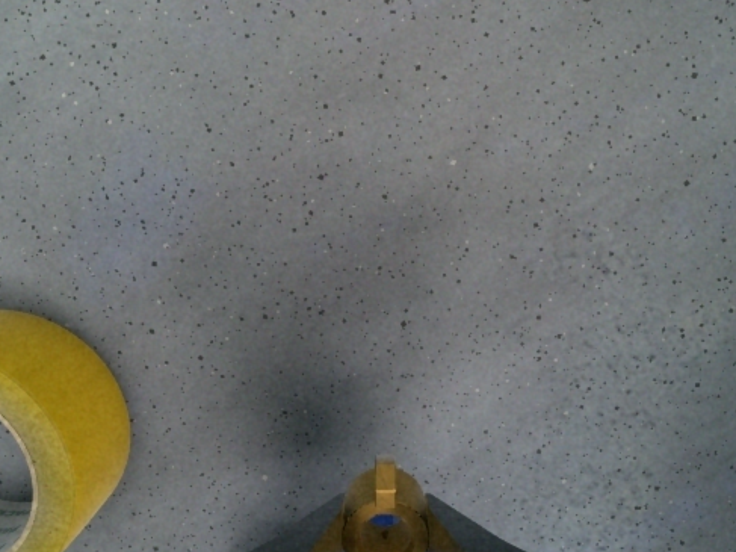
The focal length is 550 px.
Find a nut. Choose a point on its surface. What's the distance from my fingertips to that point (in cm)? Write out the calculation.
Where the fingertips would meet: at (385, 504), depth ≈ 15.1 cm
Nut: at (369, 493), depth ≈ 13.9 cm
Forward = object depth - fingertip depth = 13.9 - 15.1 = -1.2 cm
Right of the fingertips ≈ -0.4 cm
Down from the fingertips ≈ -0.8 cm
Total distance = √(forward² + right² + down²) = √((-1.2)² + (-0.4)² + (-0.8)²) = 1.5 cm
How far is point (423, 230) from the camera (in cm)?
23.0
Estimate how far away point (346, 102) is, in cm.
22.1
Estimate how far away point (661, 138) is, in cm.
22.2
